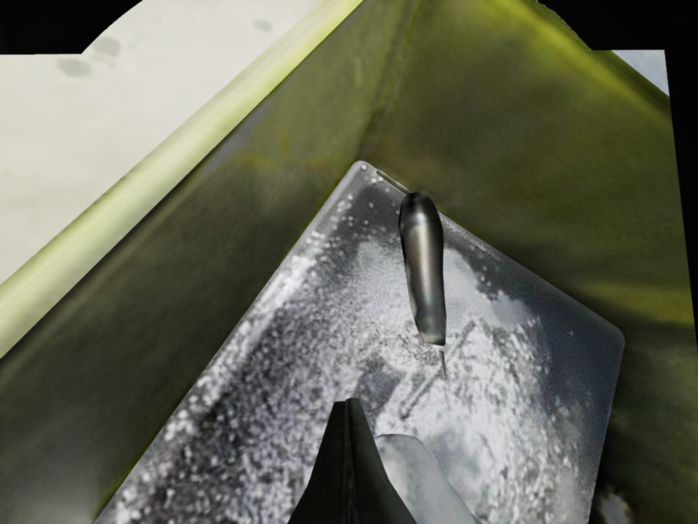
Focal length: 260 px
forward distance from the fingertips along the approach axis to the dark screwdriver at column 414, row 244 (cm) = 14.1
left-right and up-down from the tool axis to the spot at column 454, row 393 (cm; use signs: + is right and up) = [8.9, -9.3]
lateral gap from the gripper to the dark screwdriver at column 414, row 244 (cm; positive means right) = 6.3
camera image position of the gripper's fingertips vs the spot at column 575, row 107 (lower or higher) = lower
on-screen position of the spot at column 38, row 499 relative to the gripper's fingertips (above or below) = below
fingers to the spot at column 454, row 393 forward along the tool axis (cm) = 8.2
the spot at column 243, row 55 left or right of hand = left
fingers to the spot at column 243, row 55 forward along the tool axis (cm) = 26.0
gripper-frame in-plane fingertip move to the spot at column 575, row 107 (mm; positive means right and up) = [124, 108]
